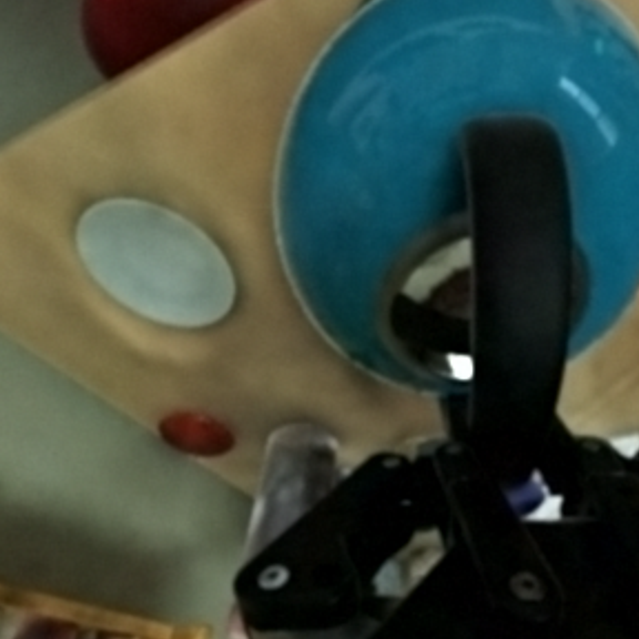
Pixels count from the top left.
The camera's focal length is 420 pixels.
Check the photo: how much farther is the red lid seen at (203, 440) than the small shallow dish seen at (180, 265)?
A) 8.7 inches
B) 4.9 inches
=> B)
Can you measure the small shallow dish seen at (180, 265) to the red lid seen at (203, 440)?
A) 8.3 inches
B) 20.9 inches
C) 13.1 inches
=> A)
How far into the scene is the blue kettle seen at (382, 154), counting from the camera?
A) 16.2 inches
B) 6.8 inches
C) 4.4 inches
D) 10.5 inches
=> B)
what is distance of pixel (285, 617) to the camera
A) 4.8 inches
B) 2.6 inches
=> B)
